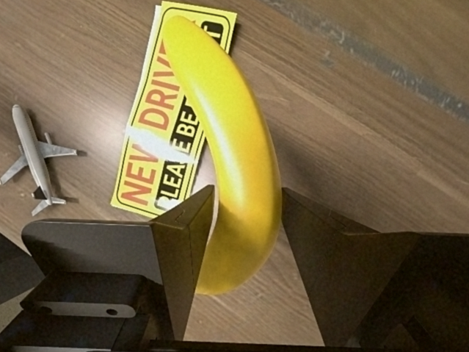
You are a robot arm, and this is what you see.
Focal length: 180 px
the white toy airplane located at (34,150) left/right of gripper: Left
forward reach from the jaw tips to the white toy airplane located at (34,150): 13.2 centimetres
